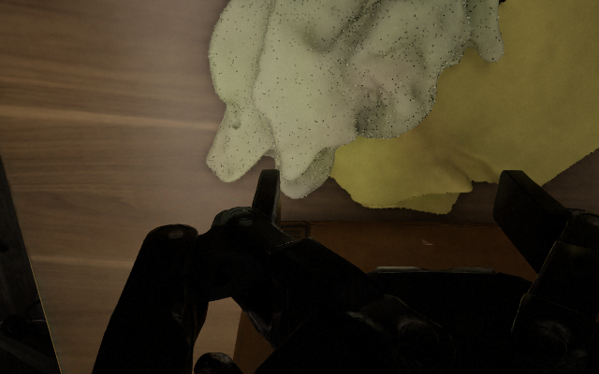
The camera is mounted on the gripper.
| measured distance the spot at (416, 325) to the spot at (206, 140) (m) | 0.322 |
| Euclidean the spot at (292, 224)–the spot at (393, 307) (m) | 0.319 |
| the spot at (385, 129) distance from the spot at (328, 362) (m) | 0.229 |
